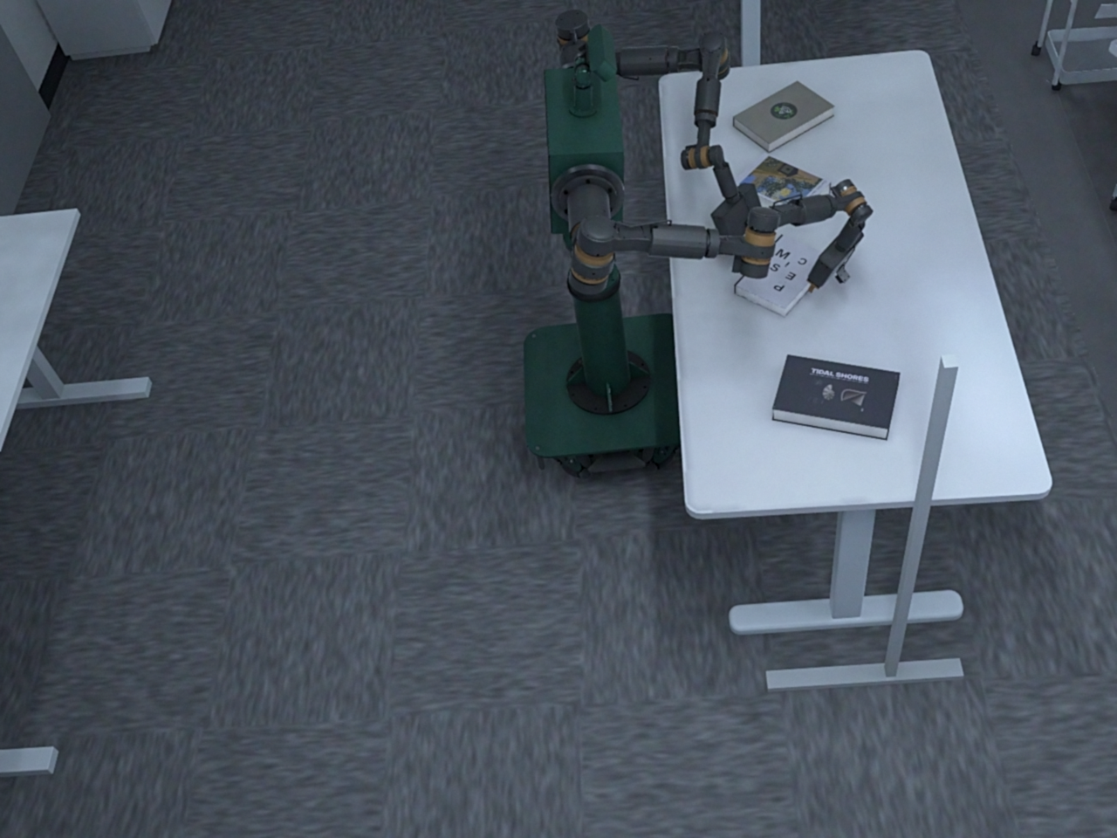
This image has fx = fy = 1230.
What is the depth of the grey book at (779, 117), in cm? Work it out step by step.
Actual size ≈ 24.5 cm
Endpoints: (747, 137), (819, 95)
Size in pixels = √((819 − 747)² + (137 − 95)²) = 83 px
Depth = focal length × actual size / size in pixels = 1230 × 24.5 / 83 = 363.1 cm
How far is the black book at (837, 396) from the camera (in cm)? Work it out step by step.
Actual size ≈ 26.6 cm
Endpoints: (778, 386), (894, 406)
Size in pixels = √((894 − 778)² + (406 − 386)²) = 118 px
Depth = focal length × actual size / size in pixels = 1230 × 26.6 / 118 = 277.3 cm
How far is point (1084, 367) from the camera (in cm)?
373.8
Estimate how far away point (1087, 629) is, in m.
3.213
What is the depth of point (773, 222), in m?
2.602
